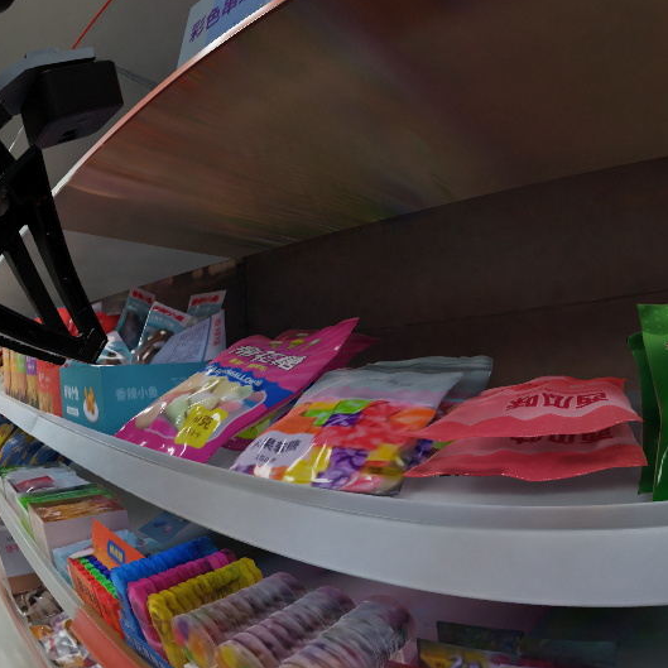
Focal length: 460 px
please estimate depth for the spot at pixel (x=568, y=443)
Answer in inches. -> ~9.1 inches
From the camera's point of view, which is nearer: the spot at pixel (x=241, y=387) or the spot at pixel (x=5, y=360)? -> the spot at pixel (x=241, y=387)
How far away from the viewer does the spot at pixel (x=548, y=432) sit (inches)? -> ~7.7 inches
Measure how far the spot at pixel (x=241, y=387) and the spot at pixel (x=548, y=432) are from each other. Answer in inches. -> ~11.2 inches
